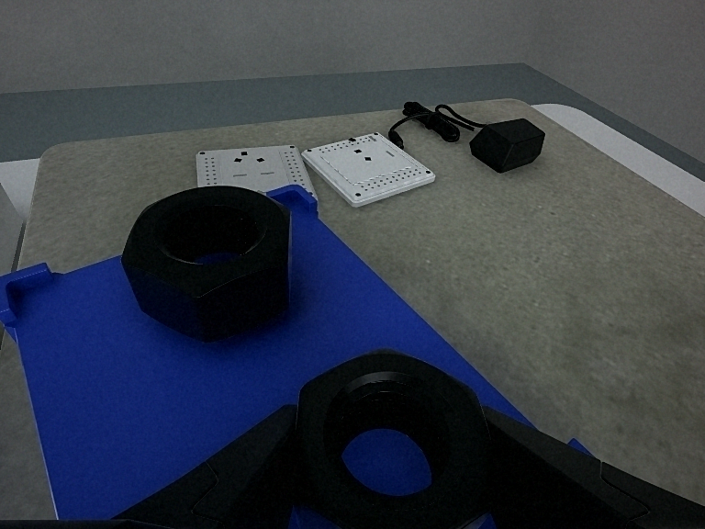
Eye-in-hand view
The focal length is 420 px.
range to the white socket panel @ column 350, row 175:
13.3 inches
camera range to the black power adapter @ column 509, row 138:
14.2 inches
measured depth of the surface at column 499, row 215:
13.0 inches
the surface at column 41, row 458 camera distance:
6.9 inches
